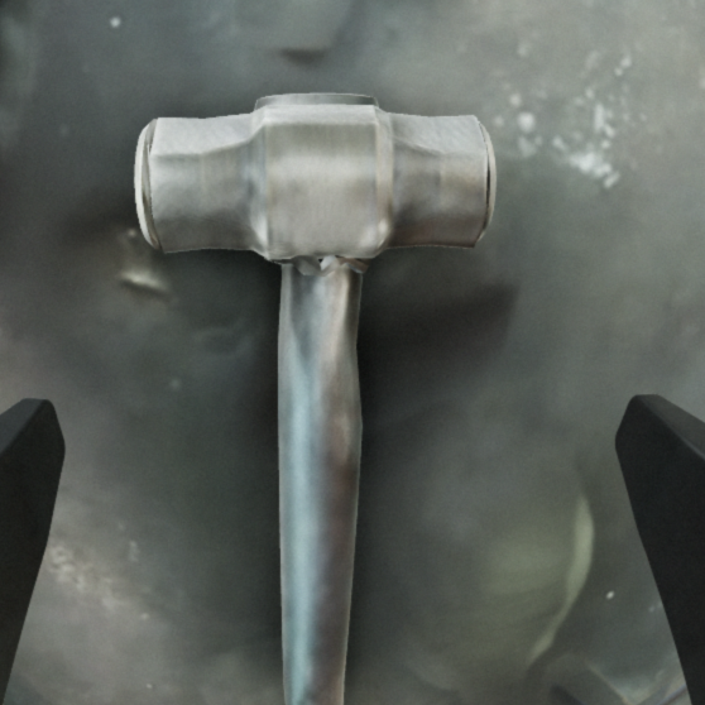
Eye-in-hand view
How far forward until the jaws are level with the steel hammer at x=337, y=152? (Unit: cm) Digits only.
6.7

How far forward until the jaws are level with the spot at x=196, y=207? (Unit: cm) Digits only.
6.5

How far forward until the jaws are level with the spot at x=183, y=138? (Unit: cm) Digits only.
7.2

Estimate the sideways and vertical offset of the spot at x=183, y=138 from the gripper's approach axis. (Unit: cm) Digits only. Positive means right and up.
[-3.4, 2.5]

